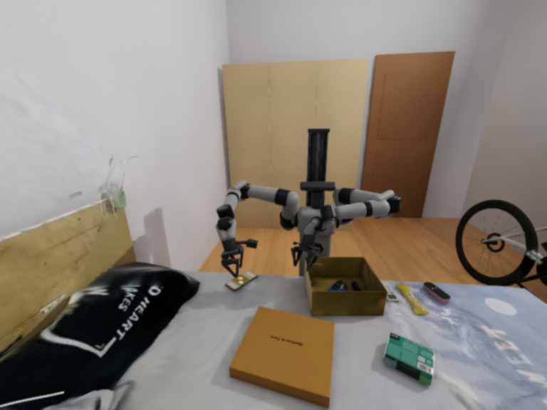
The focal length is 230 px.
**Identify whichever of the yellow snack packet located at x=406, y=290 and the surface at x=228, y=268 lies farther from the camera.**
The yellow snack packet located at x=406, y=290

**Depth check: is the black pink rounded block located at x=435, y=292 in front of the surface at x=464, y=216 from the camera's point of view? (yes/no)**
Yes

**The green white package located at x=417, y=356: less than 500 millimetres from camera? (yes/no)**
No

